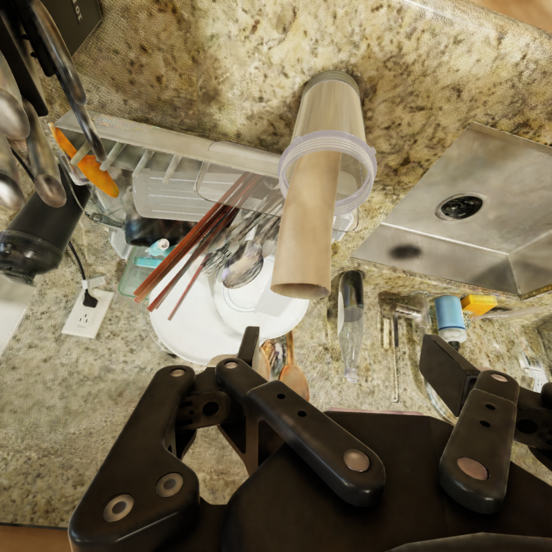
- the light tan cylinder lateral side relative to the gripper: left
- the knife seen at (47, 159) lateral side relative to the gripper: left
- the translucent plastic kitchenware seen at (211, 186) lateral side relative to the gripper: left
